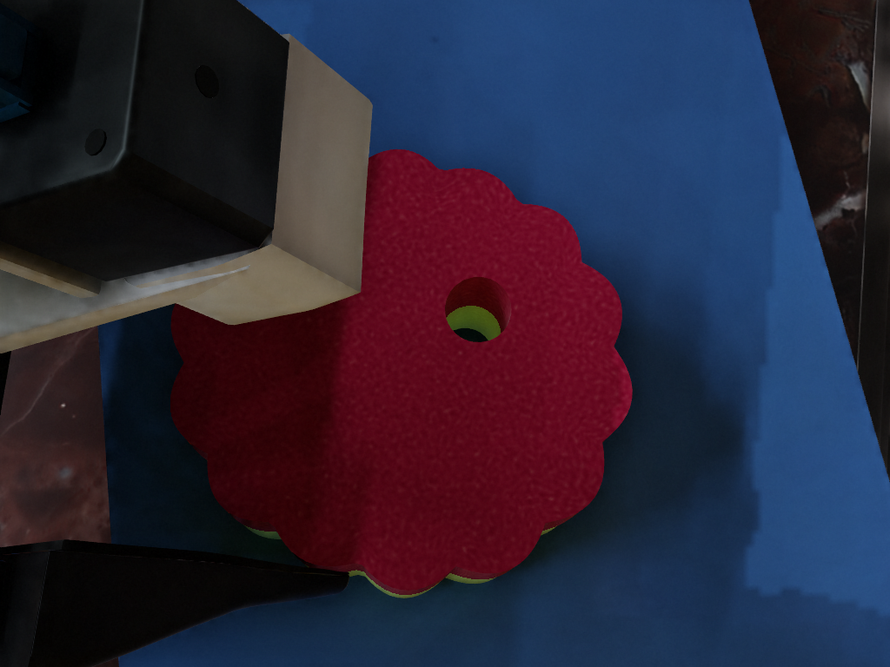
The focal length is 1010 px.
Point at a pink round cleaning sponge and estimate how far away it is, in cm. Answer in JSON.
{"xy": [428, 497], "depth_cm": 21.8}
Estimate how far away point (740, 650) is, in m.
0.249
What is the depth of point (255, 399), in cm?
22.3
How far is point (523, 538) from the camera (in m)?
0.217
